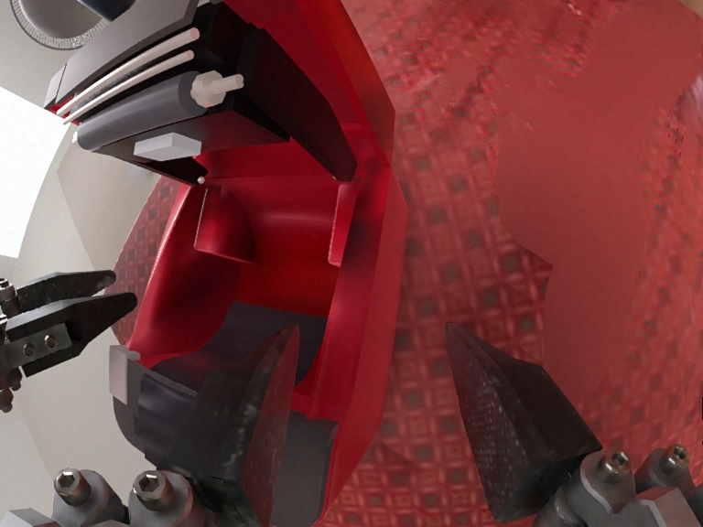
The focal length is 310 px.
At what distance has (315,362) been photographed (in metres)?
0.153

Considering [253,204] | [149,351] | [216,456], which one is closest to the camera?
[216,456]

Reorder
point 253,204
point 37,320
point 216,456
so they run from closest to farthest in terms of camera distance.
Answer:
1. point 216,456
2. point 37,320
3. point 253,204

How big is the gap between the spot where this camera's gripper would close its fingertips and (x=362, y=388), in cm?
3.0

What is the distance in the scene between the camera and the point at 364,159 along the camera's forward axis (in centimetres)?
12.4

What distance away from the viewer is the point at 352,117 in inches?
4.88

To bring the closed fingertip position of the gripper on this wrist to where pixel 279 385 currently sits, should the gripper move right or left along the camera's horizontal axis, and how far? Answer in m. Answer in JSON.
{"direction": "left", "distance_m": 0.022}

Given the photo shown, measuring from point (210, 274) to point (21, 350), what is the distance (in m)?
0.115

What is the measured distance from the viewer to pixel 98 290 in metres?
0.131

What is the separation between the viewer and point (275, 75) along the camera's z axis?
6.1cm

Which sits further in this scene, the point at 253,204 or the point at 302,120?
the point at 253,204

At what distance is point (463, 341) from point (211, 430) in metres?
0.060

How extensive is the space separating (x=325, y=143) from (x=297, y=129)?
0.017 metres

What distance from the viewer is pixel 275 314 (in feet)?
0.505

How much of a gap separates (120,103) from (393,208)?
10.9 cm

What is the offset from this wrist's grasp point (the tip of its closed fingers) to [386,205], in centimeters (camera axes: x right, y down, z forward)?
(0.7, -4.3, 2.5)

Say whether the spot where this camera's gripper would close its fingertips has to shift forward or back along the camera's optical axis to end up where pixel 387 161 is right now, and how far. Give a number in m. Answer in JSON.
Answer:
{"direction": "forward", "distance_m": 0.021}

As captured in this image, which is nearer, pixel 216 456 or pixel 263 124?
pixel 216 456

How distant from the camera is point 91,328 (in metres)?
0.092

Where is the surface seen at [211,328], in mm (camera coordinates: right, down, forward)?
(-84, 39, 174)

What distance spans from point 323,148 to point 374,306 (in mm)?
59

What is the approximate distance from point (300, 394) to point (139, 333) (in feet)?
0.267

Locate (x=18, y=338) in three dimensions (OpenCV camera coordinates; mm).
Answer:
(-117, 27, 63)

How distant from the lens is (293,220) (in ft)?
0.565

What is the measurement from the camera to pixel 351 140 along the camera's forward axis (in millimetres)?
128

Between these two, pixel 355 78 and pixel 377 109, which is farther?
pixel 377 109

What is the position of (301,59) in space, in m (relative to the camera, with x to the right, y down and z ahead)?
(-0.014, -0.059, 0.077)
